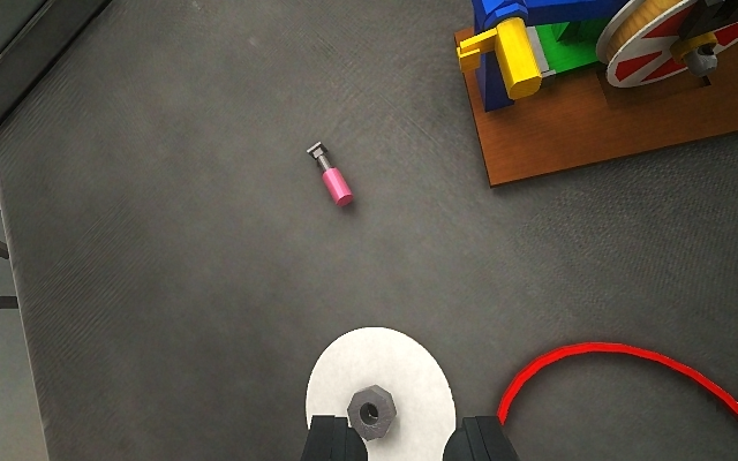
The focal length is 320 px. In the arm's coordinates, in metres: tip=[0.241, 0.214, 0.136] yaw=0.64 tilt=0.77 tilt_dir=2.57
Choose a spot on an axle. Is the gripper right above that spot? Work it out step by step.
Axle: pixel (697, 62)
Spot straight below the gripper: (442, 375)
Offset right in the picture ≈ 0.139 m
Offset up in the picture ≈ 0.160 m
Picture right, in the arm's axes = (cos(yaw), sin(yaw)) = (cos(0.64), sin(0.64)) = (0.802, 0.597)
Picture up, in the arm's axes = (-sin(yaw), cos(yaw)) = (-0.597, 0.802)
Move = offset right * picture right + offset up * picture up = 0.139 * (0.802, 0.597) + 0.160 * (-0.597, 0.802) = (0.016, 0.211) m
Target = tip + move = (0.241, 0.214) + (0.016, 0.211) = (0.257, 0.425) m
Distance to move = sqrt(0.016^2 + 0.211^2) = 0.212 m
Lined up (within 0.02 m)? 0.212 >= 0.02, so no
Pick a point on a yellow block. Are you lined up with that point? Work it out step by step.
Yellow block: pixel (517, 77)
Spot straight below the gripper: (442, 375)
Offset right in the picture ≈ 0.051 m
Offset up in the picture ≈ 0.146 m
Picture right, in the arm's axes = (cos(yaw), sin(yaw)) = (cos(0.64), sin(0.64)) = (0.802, 0.597)
Picture up, in the arm's axes = (-sin(yaw), cos(yaw)) = (-0.597, 0.802)
Move = offset right * picture right + offset up * picture up = 0.051 * (0.802, 0.597) + 0.146 * (-0.597, 0.802) = (-0.046, 0.148) m
Target = tip + move = (0.241, 0.214) + (-0.046, 0.148) = (0.195, 0.362) m
Distance to move = sqrt((-0.046)^2 + 0.148^2) = 0.155 m
Lined up (within 0.02 m)? 0.155 >= 0.02, so no
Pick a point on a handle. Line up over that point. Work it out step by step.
Handle: pixel (332, 179)
Spot straight below the gripper: (442, 375)
Offset right in the picture ≈ -0.076 m
Offset up in the picture ≈ 0.141 m
Picture right, in the arm's axes = (cos(yaw), sin(yaw)) = (cos(0.64), sin(0.64)) = (0.802, 0.597)
Picture up, in the arm's axes = (-sin(yaw), cos(yaw)) = (-0.597, 0.802)
Move = offset right * picture right + offset up * picture up = -0.076 * (0.802, 0.597) + 0.141 * (-0.597, 0.802) = (-0.145, 0.068) m
Target = tip + move = (0.241, 0.214) + (-0.145, 0.068) = (0.096, 0.282) m
Distance to move = sqrt((-0.145)^2 + 0.068^2) = 0.160 m
Lined up before the move (within 0.02 m)? 0.160 >= 0.02, so no
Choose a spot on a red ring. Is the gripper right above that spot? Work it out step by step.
Red ring: pixel (692, 375)
Spot straight below the gripper: (442, 375)
Offset right in the picture ≈ 0.125 m
Offset up in the picture ≈ 0.008 m
Picture right, in the arm's axes = (cos(yaw), sin(yaw)) = (cos(0.64), sin(0.64)) = (0.802, 0.597)
Picture up, in the arm's axes = (-sin(yaw), cos(yaw)) = (-0.597, 0.802)
Move = offset right * picture right + offset up * picture up = 0.125 * (0.802, 0.597) + 0.008 * (-0.597, 0.802) = (0.095, 0.081) m
Target = tip + move = (0.241, 0.214) + (0.095, 0.081) = (0.336, 0.295) m
Distance to move = sqrt(0.095^2 + 0.081^2) = 0.125 m
Lined up (within 0.02 m)? 0.125 >= 0.02, so no
